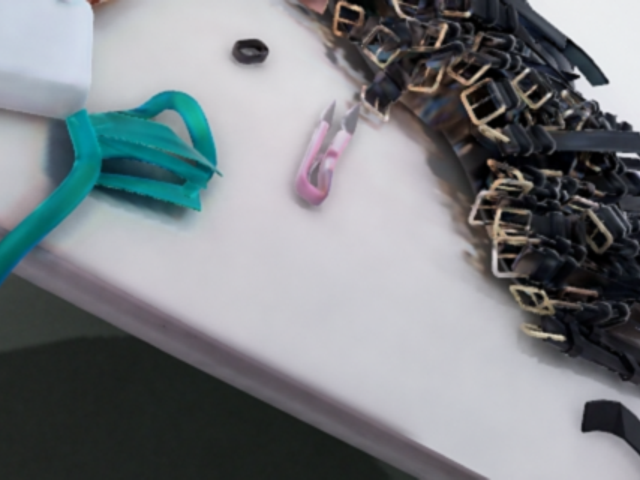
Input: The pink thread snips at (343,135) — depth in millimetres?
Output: 405
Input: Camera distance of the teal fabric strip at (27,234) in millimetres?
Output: 273
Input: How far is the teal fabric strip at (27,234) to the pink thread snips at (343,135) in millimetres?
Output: 204
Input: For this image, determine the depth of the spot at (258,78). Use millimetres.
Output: 418
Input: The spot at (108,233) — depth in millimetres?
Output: 306
